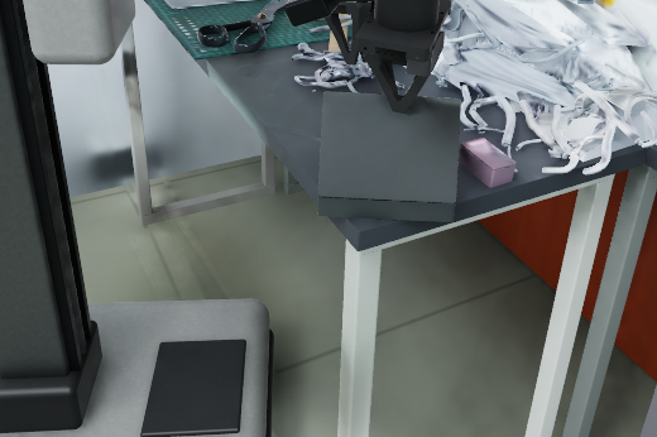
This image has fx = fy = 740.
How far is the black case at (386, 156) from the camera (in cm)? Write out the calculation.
Physical size ≈ 13.5 cm
Opposite edges: (319, 153), (458, 160)
Apparent size = sqrt((458 - 319)^2 + (160 - 153)^2) = 139 px
Distance = focal length * physical size / apparent size = 740 * 13.5 / 139 = 71.9 cm
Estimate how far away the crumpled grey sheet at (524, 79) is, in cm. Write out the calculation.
Physical size ≈ 15.4 cm
Opposite edges: (454, 63), (568, 90)
Apparent size = sqrt((568 - 454)^2 + (90 - 63)^2) = 117 px
Distance = focal length * physical size / apparent size = 740 * 15.4 / 117 = 97.4 cm
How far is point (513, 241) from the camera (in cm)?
190.6
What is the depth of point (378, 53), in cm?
66.7
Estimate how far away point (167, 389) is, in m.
1.215
